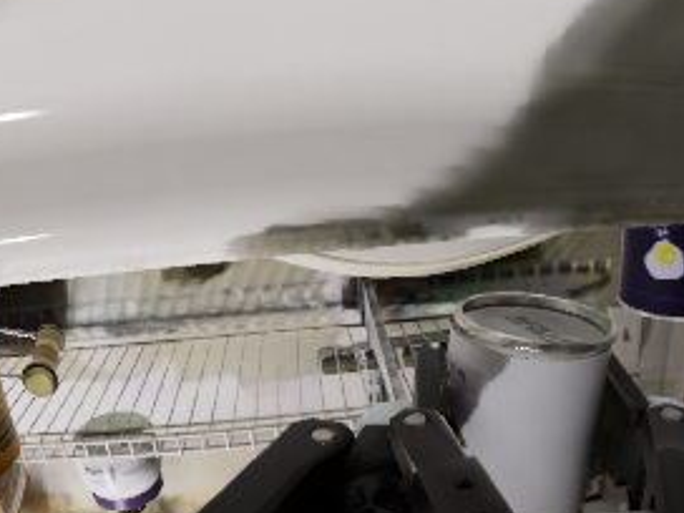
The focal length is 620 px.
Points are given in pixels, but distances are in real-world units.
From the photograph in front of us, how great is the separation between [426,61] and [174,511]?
1.065 m

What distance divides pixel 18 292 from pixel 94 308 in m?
0.128

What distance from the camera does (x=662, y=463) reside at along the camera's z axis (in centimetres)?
9.1

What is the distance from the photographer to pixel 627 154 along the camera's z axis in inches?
3.11

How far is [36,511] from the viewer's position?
0.963 metres

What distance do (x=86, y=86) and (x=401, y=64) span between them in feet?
0.117

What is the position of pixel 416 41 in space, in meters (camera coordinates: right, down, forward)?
(0.008, -0.024, 0.065)

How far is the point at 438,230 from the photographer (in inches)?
3.44

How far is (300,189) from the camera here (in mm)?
75

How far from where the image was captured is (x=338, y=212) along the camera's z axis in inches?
3.08

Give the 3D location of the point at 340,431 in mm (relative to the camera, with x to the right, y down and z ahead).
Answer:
(-1, 34, 117)

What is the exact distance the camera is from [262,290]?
0.896 metres

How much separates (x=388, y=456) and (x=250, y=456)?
908mm

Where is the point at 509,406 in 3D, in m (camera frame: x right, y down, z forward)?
(0.037, 0.033, 0.131)

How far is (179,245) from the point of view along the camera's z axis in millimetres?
80

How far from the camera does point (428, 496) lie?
0.090 m
